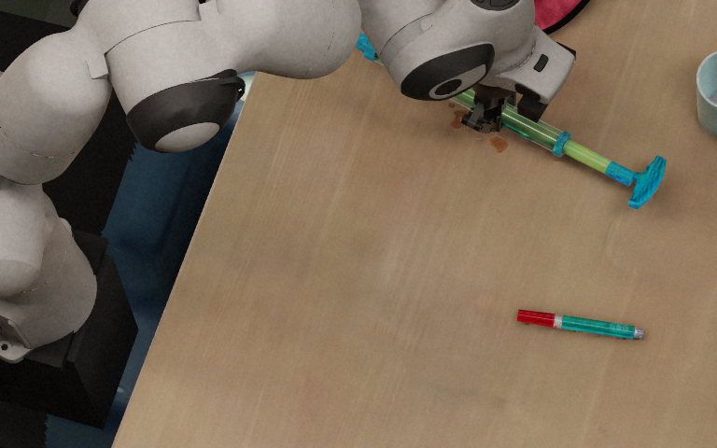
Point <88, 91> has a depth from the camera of 279 cm.
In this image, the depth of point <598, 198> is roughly 336 cm.
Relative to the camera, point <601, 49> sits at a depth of 344 cm.
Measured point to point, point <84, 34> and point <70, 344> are 62 cm apart.
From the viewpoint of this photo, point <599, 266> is 333 cm away.
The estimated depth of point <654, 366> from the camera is 328 cm.
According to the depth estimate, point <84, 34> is 280 cm from the camera.
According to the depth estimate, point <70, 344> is 332 cm from the camera.
